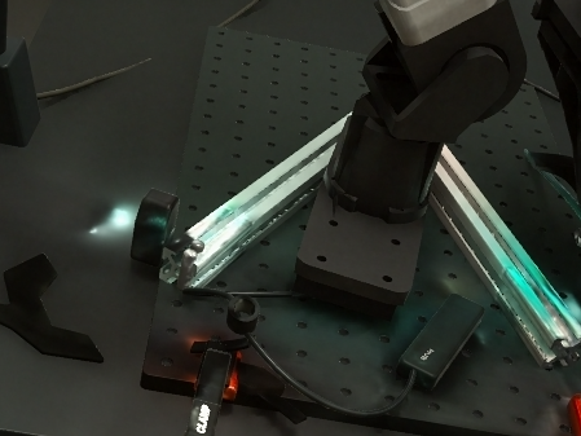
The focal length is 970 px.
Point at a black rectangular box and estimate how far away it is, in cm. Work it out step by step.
Position in the image: (439, 335)
Opposite edges: (423, 328), (458, 353)
Size in the image = sqrt((458 - 423)^2 + (353 - 328)^2) = 43 px
Physical size ≈ 2.5 cm
Depth = focal length * physical size / size in the image = 970 * 2.5 / 43 = 56.4 cm
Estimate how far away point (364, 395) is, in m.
0.54
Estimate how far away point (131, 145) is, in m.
0.72
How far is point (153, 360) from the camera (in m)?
0.53
